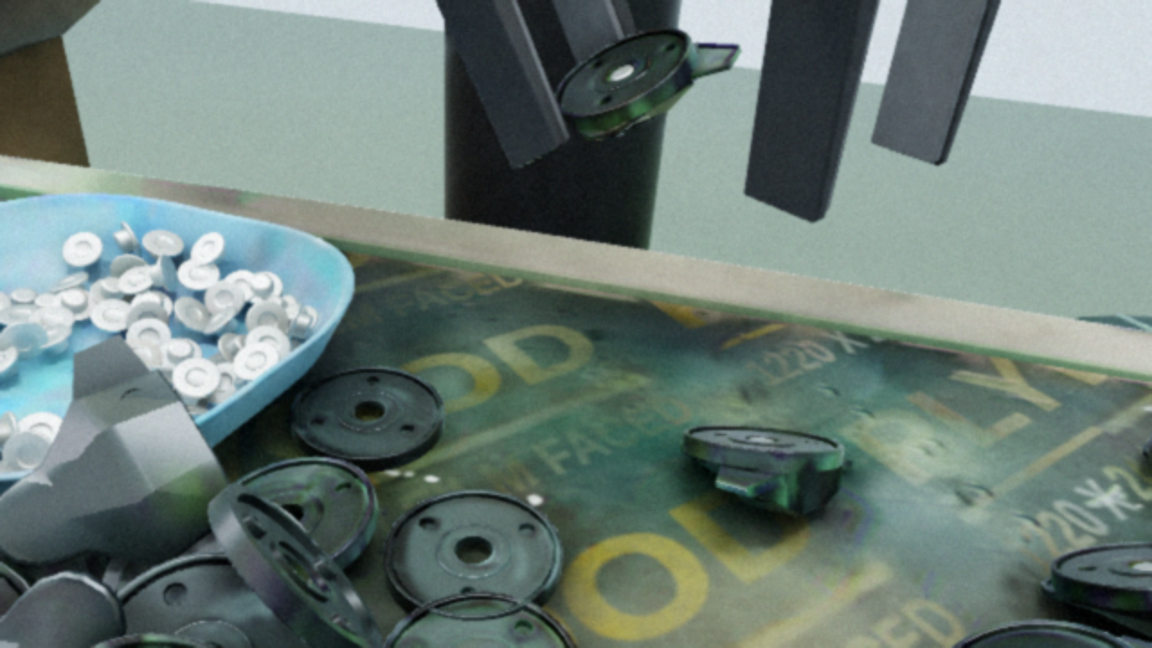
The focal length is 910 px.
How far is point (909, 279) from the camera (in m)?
1.985
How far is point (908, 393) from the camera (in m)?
0.305
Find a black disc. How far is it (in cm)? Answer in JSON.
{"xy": [463, 521], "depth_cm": 23.2}
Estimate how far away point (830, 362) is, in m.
0.317
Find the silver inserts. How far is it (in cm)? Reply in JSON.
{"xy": [220, 368], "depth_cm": 26.6}
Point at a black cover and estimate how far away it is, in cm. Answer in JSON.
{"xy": [344, 395], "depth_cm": 27.1}
